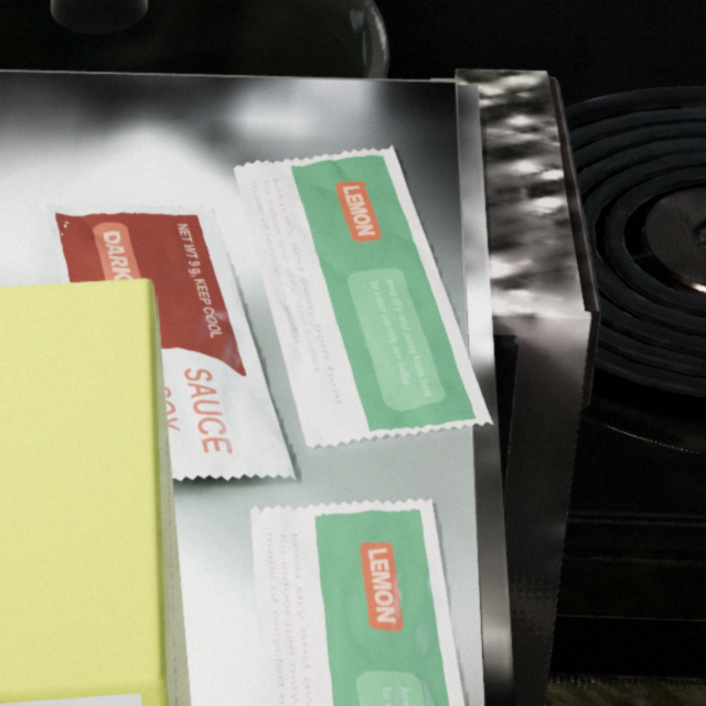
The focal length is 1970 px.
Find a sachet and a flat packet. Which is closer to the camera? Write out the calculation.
Sachet: at (333, 234), depth ≈ 43.0 cm
Flat packet: at (330, 584), depth ≈ 35.5 cm
Depths: 35.5 < 43.0
Closer: flat packet
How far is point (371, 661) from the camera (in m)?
0.342
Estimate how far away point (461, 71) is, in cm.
48.3
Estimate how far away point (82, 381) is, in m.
0.170
